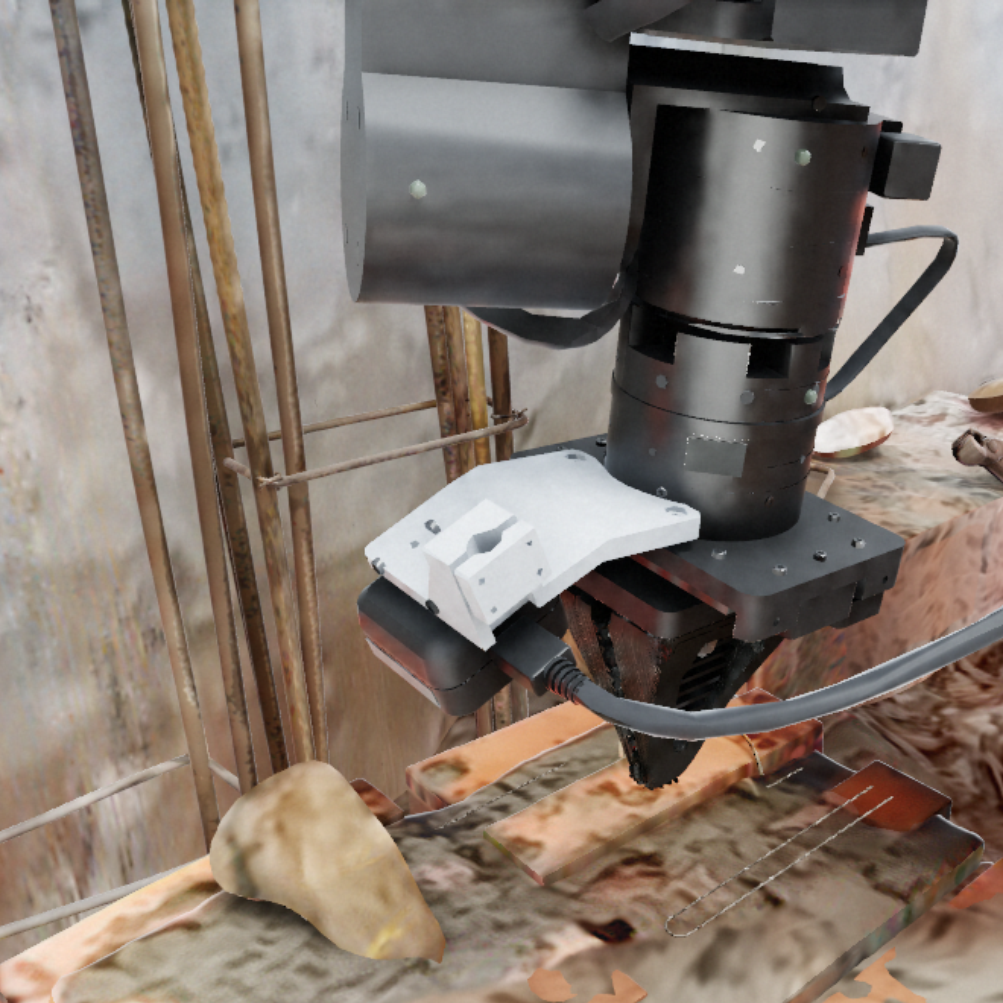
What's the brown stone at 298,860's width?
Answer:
Approx. 4.3 centimetres.
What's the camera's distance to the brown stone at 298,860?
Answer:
Approx. 41.6 centimetres.
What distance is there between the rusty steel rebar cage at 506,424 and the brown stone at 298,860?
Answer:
Approx. 24.8 centimetres.
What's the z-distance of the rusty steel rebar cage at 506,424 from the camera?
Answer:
Approx. 58.1 centimetres.
